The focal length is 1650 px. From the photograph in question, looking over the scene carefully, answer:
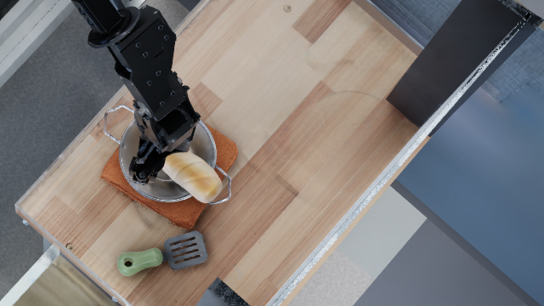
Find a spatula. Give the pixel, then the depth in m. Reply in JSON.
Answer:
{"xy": [139, 263], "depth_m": 1.595}

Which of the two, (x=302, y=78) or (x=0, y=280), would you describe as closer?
(x=302, y=78)

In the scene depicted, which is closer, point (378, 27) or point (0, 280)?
point (378, 27)

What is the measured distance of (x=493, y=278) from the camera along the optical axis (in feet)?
7.184

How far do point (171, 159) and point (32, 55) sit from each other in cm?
63.3

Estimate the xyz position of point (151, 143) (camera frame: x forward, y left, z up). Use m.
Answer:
(1.504, 0.110, 0.009)

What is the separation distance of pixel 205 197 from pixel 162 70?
229mm

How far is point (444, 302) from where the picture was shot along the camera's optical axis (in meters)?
2.174

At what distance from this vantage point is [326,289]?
2.157m

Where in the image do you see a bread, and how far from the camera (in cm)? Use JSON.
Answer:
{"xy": [187, 163], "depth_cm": 159.0}

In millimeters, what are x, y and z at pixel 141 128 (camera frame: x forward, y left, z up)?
(1437, 114, 21)

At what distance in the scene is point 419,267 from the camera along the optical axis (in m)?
2.180

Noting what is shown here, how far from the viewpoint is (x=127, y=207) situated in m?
1.624

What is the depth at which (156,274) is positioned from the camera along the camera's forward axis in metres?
1.614

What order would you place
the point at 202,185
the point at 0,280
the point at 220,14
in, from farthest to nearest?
1. the point at 0,280
2. the point at 220,14
3. the point at 202,185

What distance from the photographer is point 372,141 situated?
1.672 m

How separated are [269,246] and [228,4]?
0.828 feet

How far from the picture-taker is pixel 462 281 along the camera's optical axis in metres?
2.183

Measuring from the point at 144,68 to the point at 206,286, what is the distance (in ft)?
1.058
